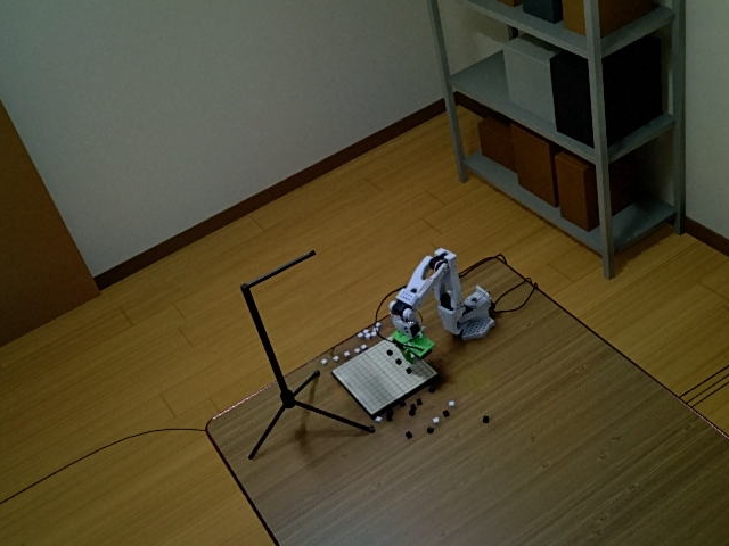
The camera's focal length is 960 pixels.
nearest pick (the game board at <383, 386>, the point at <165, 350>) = game board at <383, 386>
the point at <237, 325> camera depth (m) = 3.70
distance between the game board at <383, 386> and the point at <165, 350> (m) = 1.67
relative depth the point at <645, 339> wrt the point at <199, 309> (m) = -0.63
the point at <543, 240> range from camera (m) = 3.70
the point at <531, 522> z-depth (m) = 1.87
